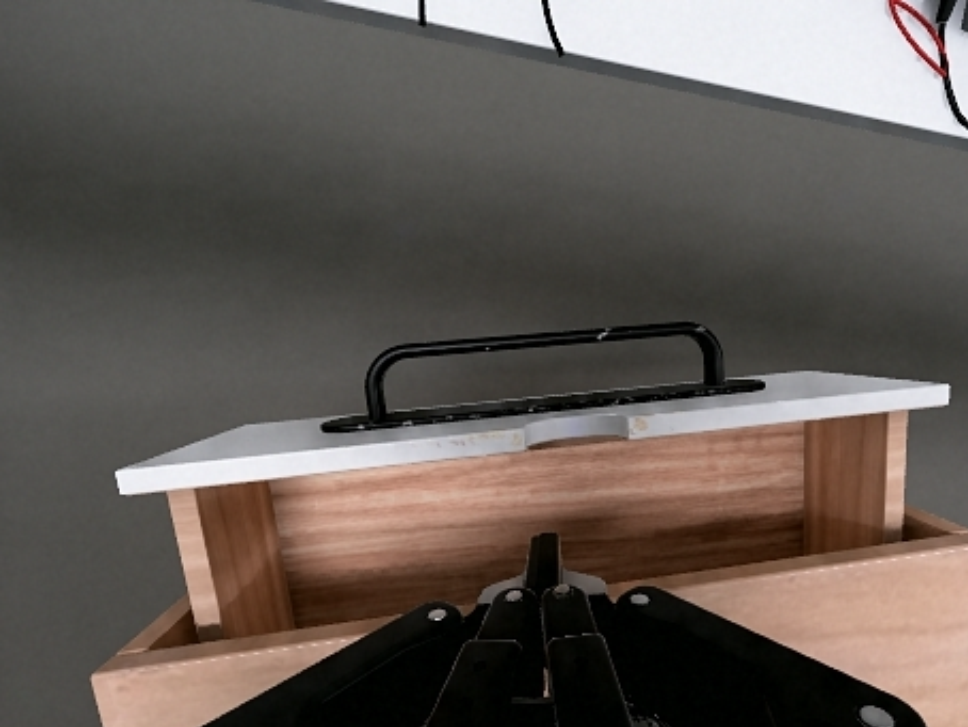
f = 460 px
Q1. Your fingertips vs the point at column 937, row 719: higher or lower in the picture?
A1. higher

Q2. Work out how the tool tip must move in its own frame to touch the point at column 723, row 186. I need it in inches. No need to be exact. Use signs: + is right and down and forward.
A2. [+5, -8, +9]

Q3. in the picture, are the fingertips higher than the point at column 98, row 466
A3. no

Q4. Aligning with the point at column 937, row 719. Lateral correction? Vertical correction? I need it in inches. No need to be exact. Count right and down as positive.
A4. [+7, +3]

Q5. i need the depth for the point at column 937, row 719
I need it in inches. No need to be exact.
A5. 8

